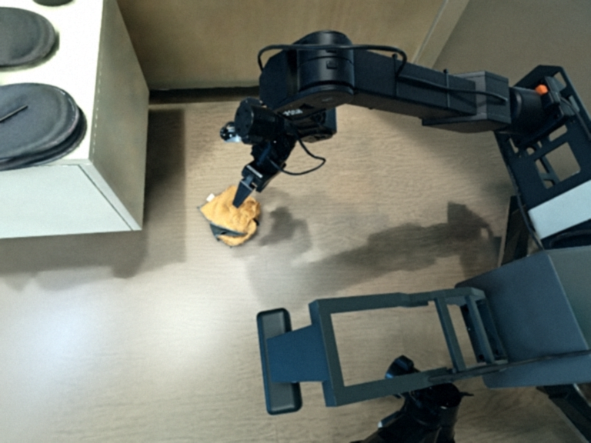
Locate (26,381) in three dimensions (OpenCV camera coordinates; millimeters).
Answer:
(-543, 323, 792)

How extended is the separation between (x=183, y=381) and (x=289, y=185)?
51.6 cm

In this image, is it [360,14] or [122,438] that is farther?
[360,14]

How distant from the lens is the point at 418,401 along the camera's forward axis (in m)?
0.609

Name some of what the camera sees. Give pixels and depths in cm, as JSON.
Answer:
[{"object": "orange cloth", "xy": [239, 218], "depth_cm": 91.8}]

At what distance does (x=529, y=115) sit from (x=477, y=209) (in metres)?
0.452

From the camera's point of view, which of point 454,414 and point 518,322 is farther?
point 454,414

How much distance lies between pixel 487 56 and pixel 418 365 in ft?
3.236

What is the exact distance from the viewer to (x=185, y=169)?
1003 millimetres

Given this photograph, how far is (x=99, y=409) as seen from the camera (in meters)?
0.785

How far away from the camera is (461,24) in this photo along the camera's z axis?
1292mm

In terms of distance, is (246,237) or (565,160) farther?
(565,160)

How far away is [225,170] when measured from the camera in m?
1.012

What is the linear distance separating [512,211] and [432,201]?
22.0 cm

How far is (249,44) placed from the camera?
0.921 m

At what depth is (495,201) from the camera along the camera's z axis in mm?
1049

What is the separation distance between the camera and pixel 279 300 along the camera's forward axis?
2.948ft

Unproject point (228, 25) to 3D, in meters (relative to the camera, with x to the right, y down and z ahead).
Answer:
(-0.147, -0.432, 0.864)
